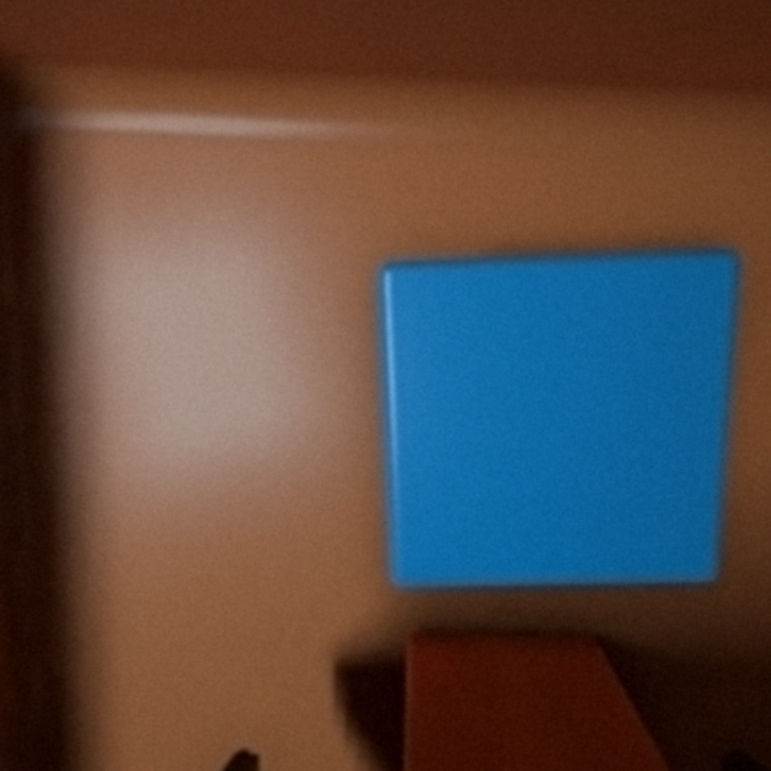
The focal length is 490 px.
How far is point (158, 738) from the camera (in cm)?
8.2
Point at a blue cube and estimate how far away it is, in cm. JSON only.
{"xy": [489, 466], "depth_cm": 4.3}
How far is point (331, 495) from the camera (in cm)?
7.6
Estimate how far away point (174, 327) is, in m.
0.07
